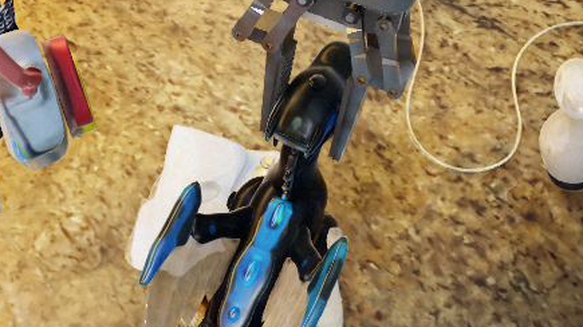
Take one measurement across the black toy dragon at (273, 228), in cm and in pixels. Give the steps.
Real span ≈ 10.9 cm
Edge pixels: (180, 194), (345, 255)
Span in the image = √((345 − 180)² + (255 − 194)²) = 176 px
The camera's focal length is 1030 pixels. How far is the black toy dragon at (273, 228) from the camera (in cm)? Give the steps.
Distance = focal length × real span / span in the image = 1030 × 10.9 / 176 = 63.8 cm
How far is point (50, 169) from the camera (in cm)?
87.0
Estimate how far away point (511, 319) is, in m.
0.82
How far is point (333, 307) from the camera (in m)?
0.81
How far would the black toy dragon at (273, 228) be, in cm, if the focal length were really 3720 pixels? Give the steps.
Distance = focal length × real span / span in the image = 3720 × 10.9 / 176 = 230.4 cm
